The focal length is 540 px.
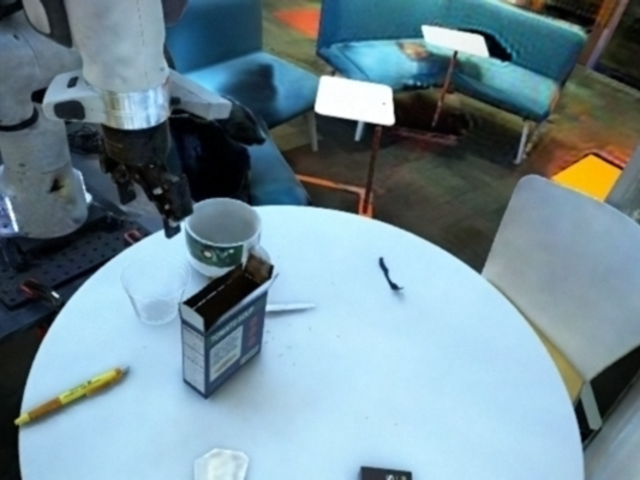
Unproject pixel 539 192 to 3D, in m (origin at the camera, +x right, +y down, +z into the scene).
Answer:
(0.536, -0.116, 1.296)

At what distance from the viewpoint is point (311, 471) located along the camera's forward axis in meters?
0.66

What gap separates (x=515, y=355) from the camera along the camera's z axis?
84.9 cm

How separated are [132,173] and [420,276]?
1.701 ft

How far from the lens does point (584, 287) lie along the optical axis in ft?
4.13

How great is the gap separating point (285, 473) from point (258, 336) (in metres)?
0.18

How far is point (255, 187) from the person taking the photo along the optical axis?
2.13 meters

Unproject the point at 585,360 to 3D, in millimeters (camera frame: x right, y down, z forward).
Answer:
(621, 282, 1238)

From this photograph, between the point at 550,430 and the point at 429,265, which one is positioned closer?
the point at 550,430

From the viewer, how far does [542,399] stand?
0.79 metres

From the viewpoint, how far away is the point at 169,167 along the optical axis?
2181 mm

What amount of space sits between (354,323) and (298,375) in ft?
0.45

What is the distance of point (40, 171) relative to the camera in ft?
3.25

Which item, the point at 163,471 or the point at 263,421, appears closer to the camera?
the point at 163,471

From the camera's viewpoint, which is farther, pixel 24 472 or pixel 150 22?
pixel 24 472

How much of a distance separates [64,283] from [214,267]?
377 mm

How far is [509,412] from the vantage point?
76.5cm
